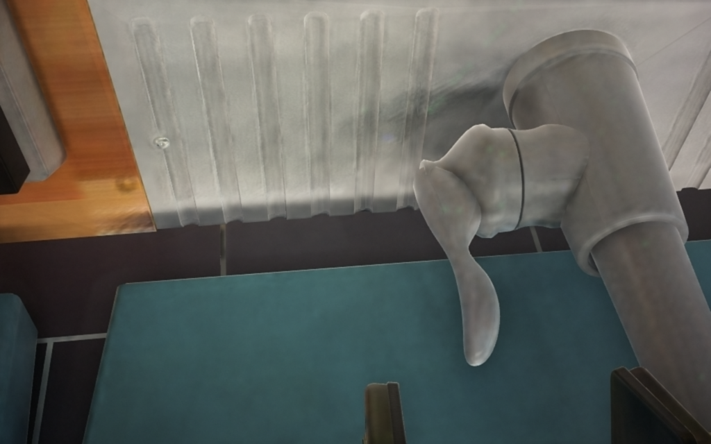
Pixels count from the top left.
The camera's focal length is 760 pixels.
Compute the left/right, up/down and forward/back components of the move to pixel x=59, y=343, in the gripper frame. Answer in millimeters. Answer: The gripper should go 142 mm to the left, 29 mm down and 116 mm forward.
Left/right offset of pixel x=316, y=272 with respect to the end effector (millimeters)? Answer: My estimate is 45 mm to the left.
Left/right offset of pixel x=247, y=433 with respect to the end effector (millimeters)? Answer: My estimate is 64 mm to the left.
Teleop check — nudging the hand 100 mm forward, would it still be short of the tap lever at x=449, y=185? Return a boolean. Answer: false
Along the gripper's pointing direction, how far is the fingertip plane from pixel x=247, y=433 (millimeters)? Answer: Pixel x=247, y=433 is 53 mm ahead.
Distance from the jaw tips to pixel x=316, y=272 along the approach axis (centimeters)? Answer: Pixel x=316, y=272 is 10.5 cm ahead.
